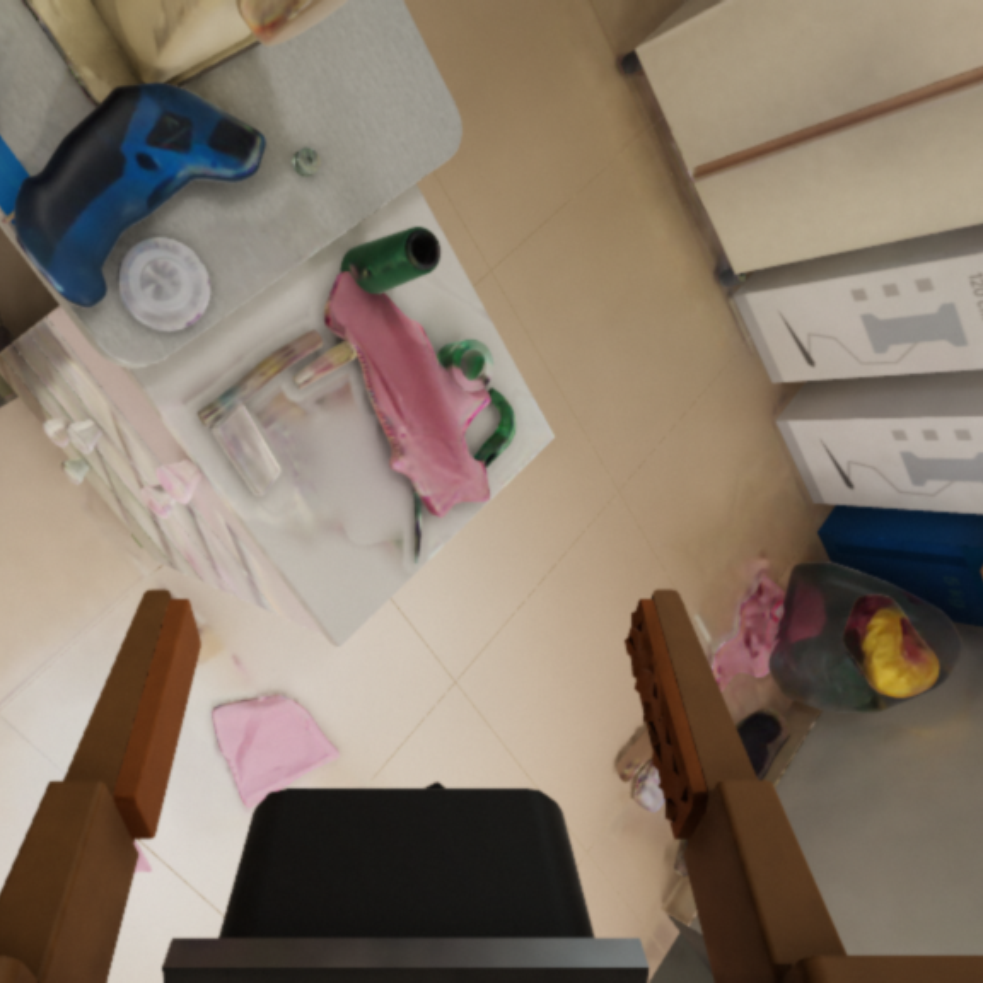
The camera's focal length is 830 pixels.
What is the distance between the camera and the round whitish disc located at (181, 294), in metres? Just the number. 0.623
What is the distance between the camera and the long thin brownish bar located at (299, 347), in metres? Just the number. 0.717
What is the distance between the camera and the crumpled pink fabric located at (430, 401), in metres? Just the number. 0.780
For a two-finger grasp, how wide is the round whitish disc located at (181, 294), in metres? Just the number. 0.068
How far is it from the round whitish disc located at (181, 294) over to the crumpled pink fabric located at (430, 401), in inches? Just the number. 10.0
